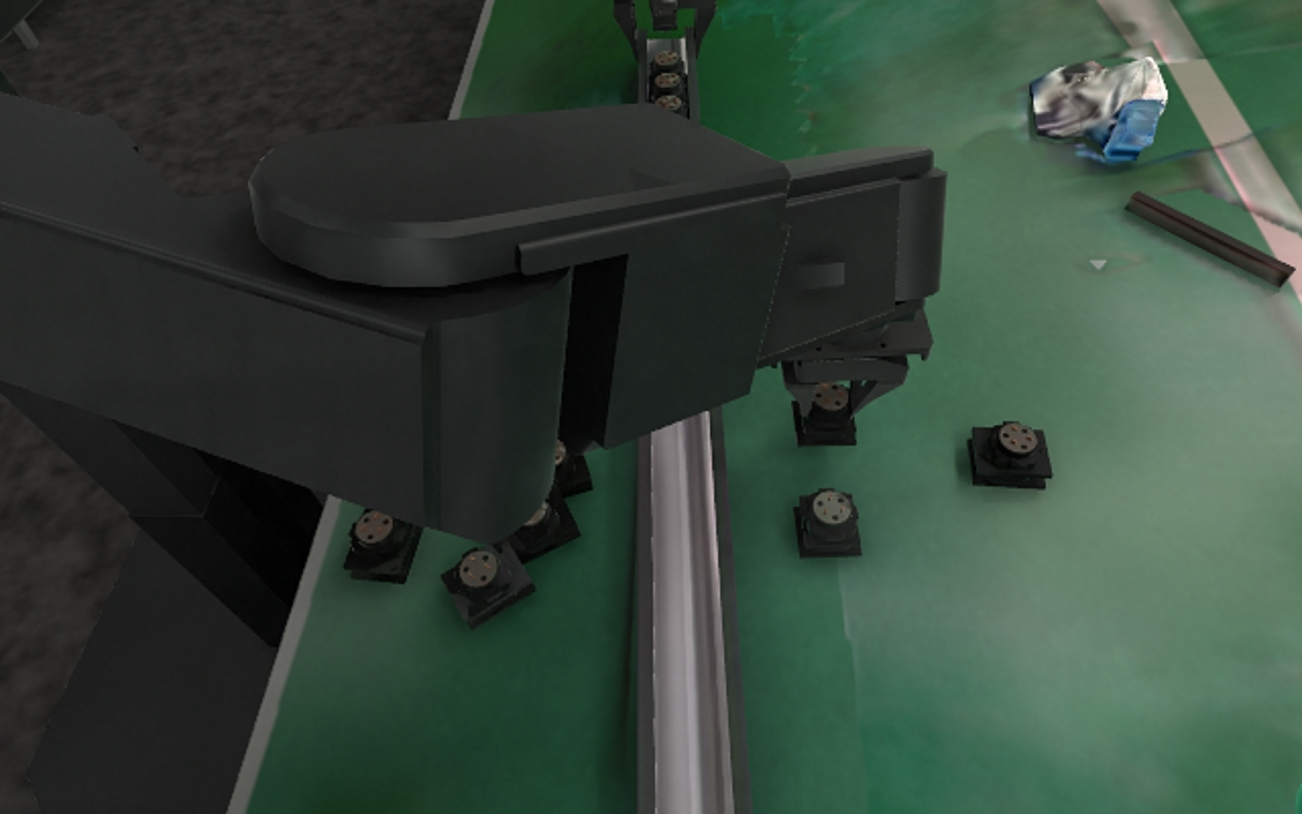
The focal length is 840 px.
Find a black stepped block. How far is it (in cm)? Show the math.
Pixel: (814, 526)
Edge pixels: (823, 488), (830, 557)
Span in the image = √((830 - 823)² + (557 - 488)²) = 69 px
Real span ≈ 5.1 cm
Distance = focal length · real span / span in the image = 840 · 5.1 / 69 = 62.1 cm
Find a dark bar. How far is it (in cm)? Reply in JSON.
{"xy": [1172, 222], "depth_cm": 77.5}
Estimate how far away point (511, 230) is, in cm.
22.3
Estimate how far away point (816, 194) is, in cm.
34.9
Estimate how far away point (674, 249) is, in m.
0.264
